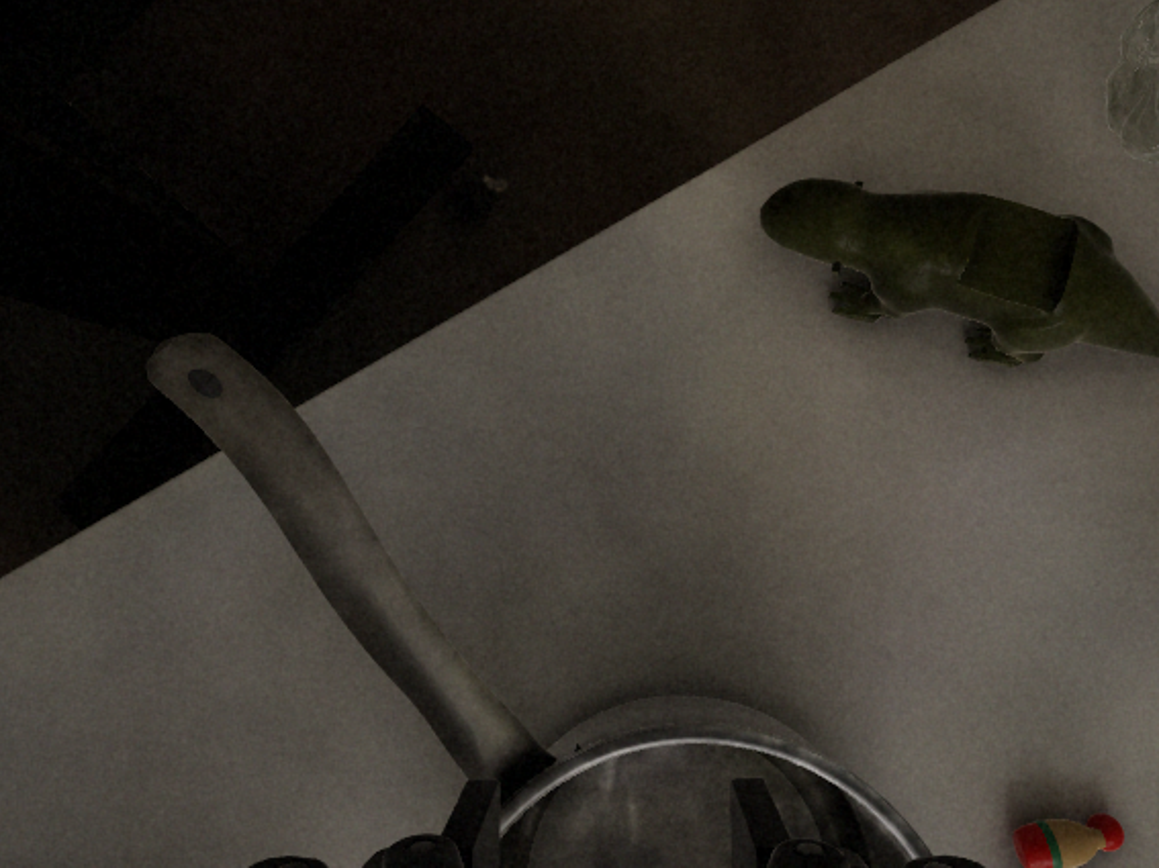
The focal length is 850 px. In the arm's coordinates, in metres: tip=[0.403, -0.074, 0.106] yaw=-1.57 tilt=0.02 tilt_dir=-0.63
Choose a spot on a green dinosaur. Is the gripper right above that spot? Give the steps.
Green dinosaur: pixel (969, 244)
Where the gripper would land: (615, 744)
Gap right in the picture: about 0.114 m
Gap up in the picture: about 0.147 m
Picture right, in the arm's axes = (cos(yaw), sin(yaw)) = (cos(-1.57), sin(-1.57)) = (0.001, -1.000)
Picture up, in the arm's axes = (-sin(yaw), cos(yaw)) = (1.000, 0.001)
Move = gap right * picture right + gap up * picture up = 0.114 * (0.001, -1.000) + 0.147 * (1.000, 0.001) = (0.147, -0.114) m
New position = tip + move = (0.403, -0.074) + (0.147, -0.114) = (0.550, -0.188) m
Length of the move = sqrt(0.147^2 + (-0.114)^2) = 0.186 m
Lined up (within 0.02 m)? 0.186 >= 0.02, so no
